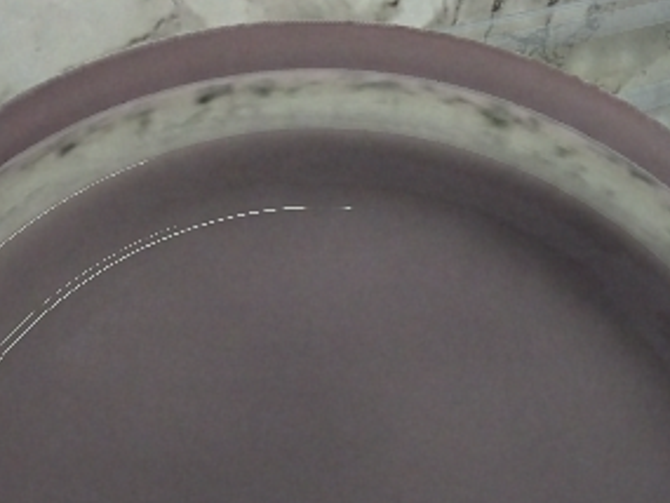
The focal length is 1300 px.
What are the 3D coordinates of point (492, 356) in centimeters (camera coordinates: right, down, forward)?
(1.0, 0.7, 8.6)

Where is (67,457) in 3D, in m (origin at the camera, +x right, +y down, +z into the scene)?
(-0.017, 0.013, 0.083)

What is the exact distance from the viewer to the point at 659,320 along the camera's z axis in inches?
3.36

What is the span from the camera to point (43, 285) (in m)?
0.085

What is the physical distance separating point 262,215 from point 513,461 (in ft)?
0.076

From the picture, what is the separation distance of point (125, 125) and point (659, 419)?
0.130 feet

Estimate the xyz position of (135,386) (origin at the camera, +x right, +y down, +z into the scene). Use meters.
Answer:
(-0.013, 0.009, 0.084)

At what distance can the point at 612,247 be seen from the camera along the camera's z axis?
0.085 meters

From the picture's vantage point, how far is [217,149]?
3.37 inches

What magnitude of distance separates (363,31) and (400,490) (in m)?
0.032

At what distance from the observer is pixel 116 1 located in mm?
251

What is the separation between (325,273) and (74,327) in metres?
0.017

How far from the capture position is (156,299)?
86 mm

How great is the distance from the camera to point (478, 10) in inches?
11.98

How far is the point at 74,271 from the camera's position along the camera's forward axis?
86mm

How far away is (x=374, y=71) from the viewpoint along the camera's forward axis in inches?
3.44

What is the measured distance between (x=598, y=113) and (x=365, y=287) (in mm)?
20

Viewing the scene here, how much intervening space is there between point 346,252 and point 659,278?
2.0 cm
